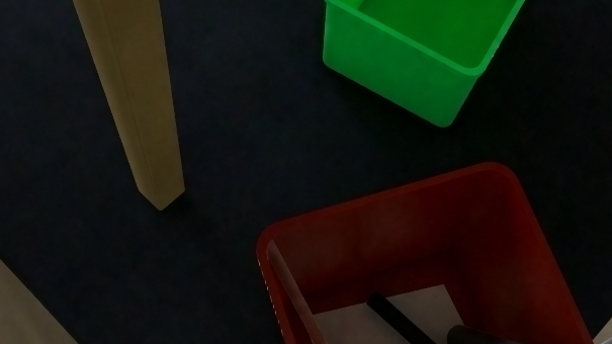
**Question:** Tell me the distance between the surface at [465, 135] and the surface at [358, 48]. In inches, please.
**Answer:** Around 3.6 in, point to point.

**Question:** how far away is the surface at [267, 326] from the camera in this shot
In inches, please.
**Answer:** Approximately 17.7 in.

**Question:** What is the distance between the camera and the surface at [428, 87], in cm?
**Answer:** Estimated at 47.4 cm.

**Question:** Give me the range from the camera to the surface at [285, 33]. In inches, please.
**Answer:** Estimated at 20.9 in.

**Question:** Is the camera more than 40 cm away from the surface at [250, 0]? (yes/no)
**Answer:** yes

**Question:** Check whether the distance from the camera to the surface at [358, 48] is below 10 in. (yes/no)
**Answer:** no

